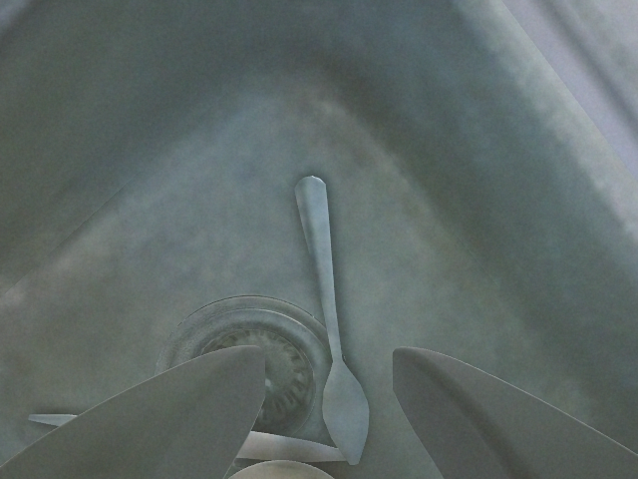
depth gap the utensil seen at (x=348, y=402) vs pixel (x=320, y=83)	0.054 m
measured depth of pixel (x=523, y=382)	0.378 m
pixel (x=133, y=449) depth	0.077 m
depth excess of pixel (x=351, y=275) over pixel (x=605, y=233)	0.186 m
pixel (x=33, y=165)/pixel (x=497, y=385) farther from lens	Pixel (x=33, y=165)
d(the utensil seen at (x=348, y=402), pixel (x=605, y=233))	0.239 m
pixel (x=497, y=385) → pixel (x=320, y=83) length	0.255 m
